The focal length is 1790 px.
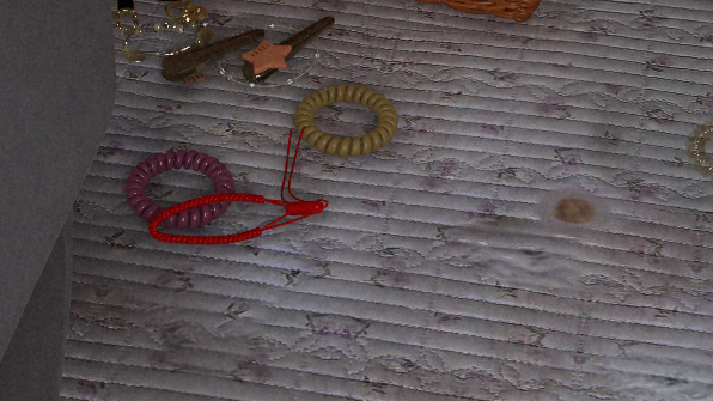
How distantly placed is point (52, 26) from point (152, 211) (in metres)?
0.514

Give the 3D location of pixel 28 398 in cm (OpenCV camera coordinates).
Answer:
(-6.9, 4.2, 38.0)

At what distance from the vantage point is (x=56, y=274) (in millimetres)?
390

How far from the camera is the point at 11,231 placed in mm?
337

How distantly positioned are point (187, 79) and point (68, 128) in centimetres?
58.4

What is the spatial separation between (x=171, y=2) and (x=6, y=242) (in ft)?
2.217

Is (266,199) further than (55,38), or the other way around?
(266,199)

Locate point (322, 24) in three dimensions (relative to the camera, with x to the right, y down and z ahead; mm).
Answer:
(-18, -95, 972)

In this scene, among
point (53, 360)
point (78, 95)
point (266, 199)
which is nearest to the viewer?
point (78, 95)

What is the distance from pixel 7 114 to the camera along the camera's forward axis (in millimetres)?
325

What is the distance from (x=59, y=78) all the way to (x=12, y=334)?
0.168 ft

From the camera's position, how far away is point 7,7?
318mm

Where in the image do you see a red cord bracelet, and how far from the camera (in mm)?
[294, 210], 852 mm

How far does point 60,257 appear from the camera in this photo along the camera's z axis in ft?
1.282

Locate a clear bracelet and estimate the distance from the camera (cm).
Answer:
[302,76], 94.6 cm

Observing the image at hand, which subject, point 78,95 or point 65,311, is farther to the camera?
point 65,311

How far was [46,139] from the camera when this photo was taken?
0.350 metres

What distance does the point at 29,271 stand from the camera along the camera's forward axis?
13.82 inches

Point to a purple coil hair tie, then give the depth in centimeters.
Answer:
(138, 190), 86.5 centimeters

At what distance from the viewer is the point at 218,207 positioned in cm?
86.0

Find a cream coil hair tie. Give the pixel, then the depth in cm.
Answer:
[354,93], 93.9 cm

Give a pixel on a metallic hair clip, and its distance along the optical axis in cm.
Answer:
(180, 66), 93.8 cm
